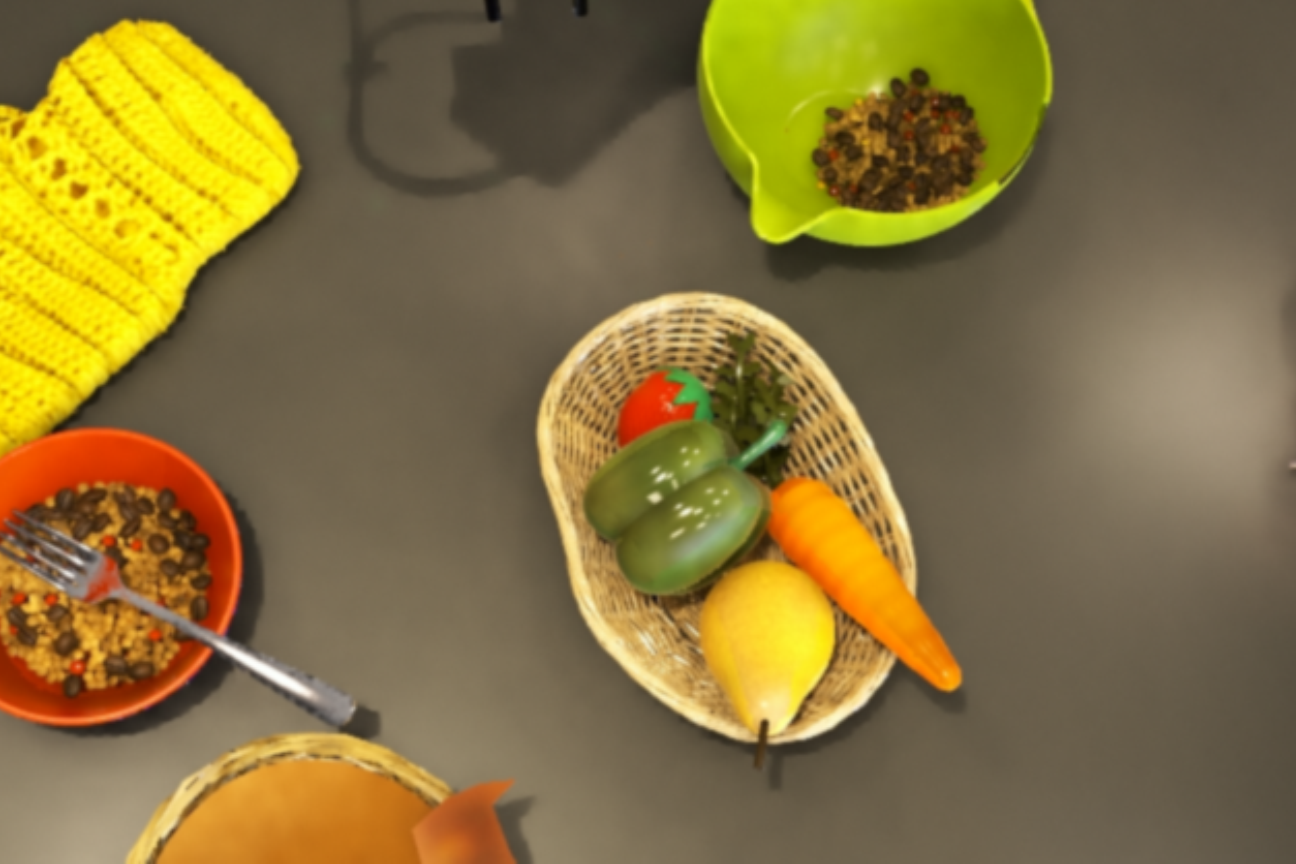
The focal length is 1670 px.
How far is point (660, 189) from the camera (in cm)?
93.2
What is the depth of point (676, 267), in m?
0.92
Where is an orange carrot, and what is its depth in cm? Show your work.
Position in the image: (819, 513)
Edge pixels: (827, 595), (882, 551)
Size in the image = sqrt((882 - 827)^2 + (595 - 551)^2) = 70 px
Physical size ≈ 3.4 cm
Depth = focal length * physical size / size in the image = 1670 * 3.4 / 70 = 81.1 cm
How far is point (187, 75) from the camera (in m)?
0.89
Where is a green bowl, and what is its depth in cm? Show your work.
Position in the image: (798, 58)
Edge pixels: (701, 108), (1045, 108)
Size in the image = 1045 - 701 = 344 px
Physical size ≈ 18.6 cm
Depth = focal length * physical size / size in the image = 1670 * 18.6 / 344 = 90.3 cm
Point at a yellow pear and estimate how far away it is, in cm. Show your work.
Position in the image: (780, 614)
Edge pixels: (717, 683), (834, 630)
Size in the image = sqrt((834 - 717)^2 + (683 - 630)^2) = 128 px
Physical size ≈ 6.3 cm
Depth = focal length * physical size / size in the image = 1670 * 6.3 / 128 = 82.2 cm
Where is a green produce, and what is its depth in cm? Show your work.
Position in the image: (668, 511)
Edge pixels: (582, 507), (772, 507)
Size in the image = 772 - 582 = 190 px
Physical size ≈ 9.3 cm
Depth = focal length * physical size / size in the image = 1670 * 9.3 / 190 = 81.7 cm
